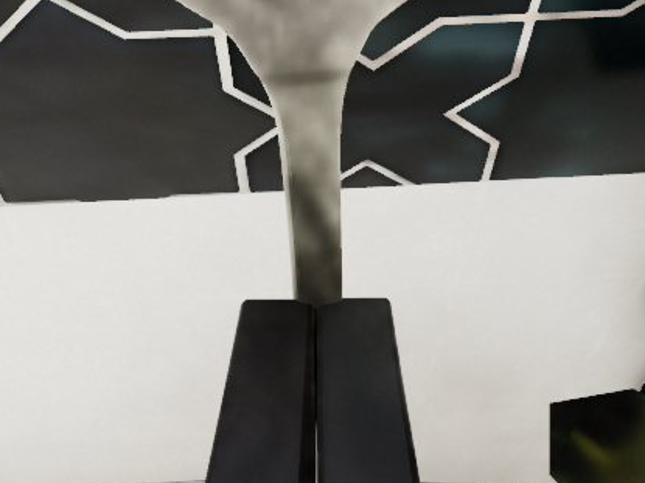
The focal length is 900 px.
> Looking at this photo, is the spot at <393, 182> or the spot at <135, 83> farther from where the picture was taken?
the spot at <393, 182>
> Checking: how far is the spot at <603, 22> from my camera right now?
about 31.3 cm
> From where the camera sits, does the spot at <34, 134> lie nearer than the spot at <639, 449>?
no
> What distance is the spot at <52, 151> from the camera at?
about 36.1 cm
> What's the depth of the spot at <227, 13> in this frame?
about 7.4 cm
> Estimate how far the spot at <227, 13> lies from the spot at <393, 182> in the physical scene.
about 32.4 cm
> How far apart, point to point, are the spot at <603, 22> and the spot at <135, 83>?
about 16.7 cm
